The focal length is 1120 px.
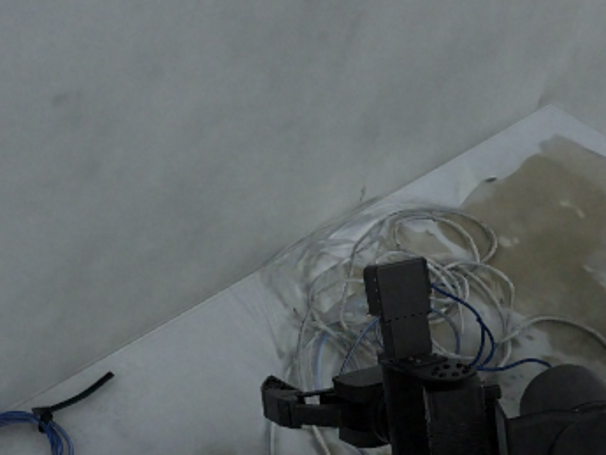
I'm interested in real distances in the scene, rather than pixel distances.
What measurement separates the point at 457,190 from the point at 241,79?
0.553 metres

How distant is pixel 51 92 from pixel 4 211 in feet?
0.428

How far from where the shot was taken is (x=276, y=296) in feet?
4.811

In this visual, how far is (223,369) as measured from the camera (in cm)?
135.6

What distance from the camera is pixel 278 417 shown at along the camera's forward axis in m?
0.939

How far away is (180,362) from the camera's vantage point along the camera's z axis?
4.444ft

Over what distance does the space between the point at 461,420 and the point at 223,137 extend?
0.574 m

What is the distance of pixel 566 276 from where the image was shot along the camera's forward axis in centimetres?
158.0

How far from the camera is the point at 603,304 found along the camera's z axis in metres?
1.546

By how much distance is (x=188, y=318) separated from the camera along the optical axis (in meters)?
1.412

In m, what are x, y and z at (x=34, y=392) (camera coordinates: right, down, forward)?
(-0.310, 0.190, 1.286)

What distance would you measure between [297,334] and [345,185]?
0.246 meters

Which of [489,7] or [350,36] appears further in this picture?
[489,7]

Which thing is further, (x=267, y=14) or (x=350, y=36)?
(x=350, y=36)

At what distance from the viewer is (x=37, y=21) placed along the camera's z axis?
0.980 metres

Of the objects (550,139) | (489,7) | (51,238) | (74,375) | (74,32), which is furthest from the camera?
(550,139)

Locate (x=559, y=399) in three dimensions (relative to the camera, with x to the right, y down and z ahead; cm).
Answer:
(18.0, 12.1, 78.6)

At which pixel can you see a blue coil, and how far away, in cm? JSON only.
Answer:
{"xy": [16, 417], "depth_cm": 124.7}
